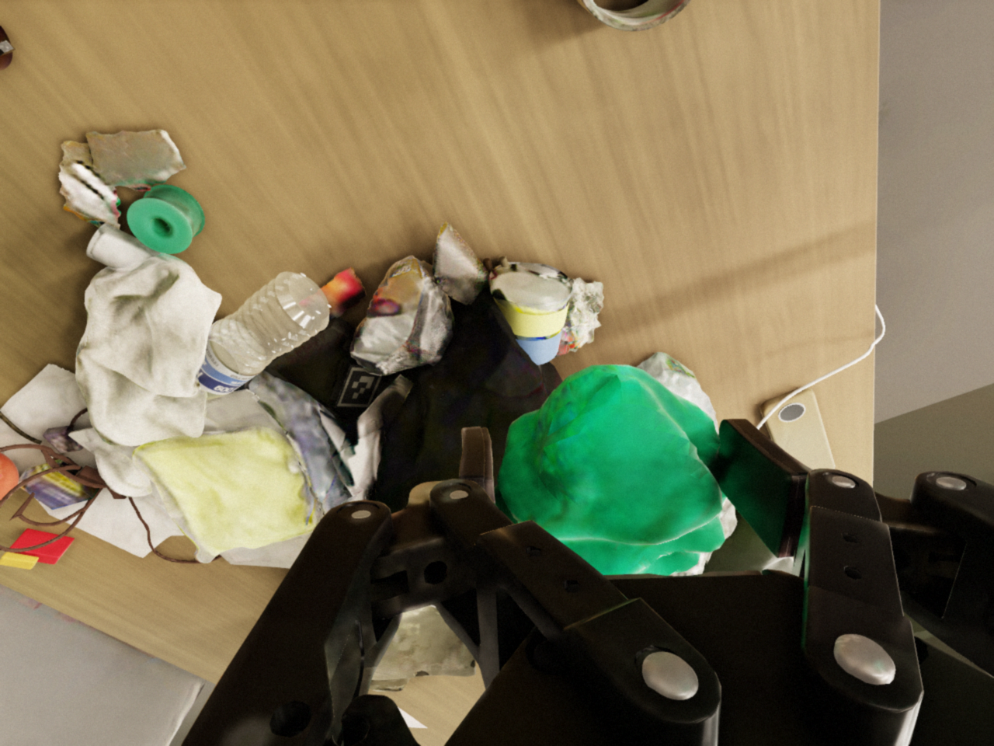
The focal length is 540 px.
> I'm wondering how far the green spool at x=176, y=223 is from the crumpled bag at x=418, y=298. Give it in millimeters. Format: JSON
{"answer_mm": 196}
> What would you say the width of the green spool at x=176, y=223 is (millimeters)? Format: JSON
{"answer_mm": 54}
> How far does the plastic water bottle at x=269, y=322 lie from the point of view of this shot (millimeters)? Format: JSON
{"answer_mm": 454}
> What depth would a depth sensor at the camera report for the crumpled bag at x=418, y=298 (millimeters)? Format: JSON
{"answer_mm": 463}
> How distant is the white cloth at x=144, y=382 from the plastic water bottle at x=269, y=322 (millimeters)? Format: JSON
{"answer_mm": 124}
